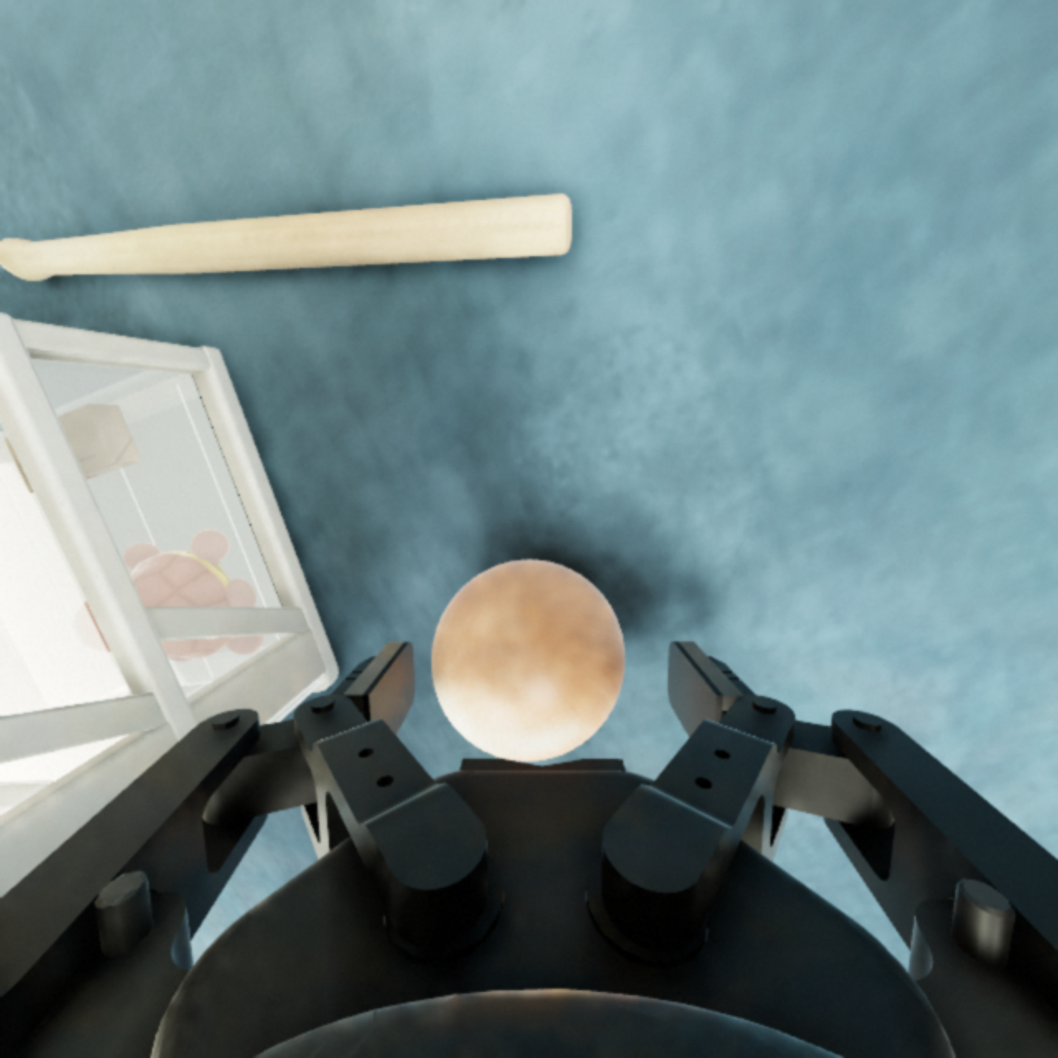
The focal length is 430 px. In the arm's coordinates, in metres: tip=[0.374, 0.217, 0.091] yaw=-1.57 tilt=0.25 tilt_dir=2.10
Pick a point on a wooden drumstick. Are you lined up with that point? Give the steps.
Wooden drumstick: at (104, 253)
Where the gripper would land: (552, 629)
Offset right in the picture ≈ -0.168 m
Offset up in the picture ≈ 0.143 m
Picture right, in the arm's axes = (cos(yaw), sin(yaw)) = (cos(-1.57), sin(-1.57)) = (0.001, -1.000)
Picture up, in the arm's axes = (-sin(yaw), cos(yaw)) = (1.000, 0.001)
Move = offset right × picture right + offset up × picture up = -0.168 × (0.001, -1.000) + 0.143 × (1.000, 0.001) = (0.143, 0.168) m
Goal = tip + move = (0.374, 0.217) + (0.143, 0.168) = (0.517, 0.385) m
Distance to move = √(0.143² + 0.168²) = 0.221 m
Lined up (within 0.02 m)? 0.221 ≥ 0.02, so no
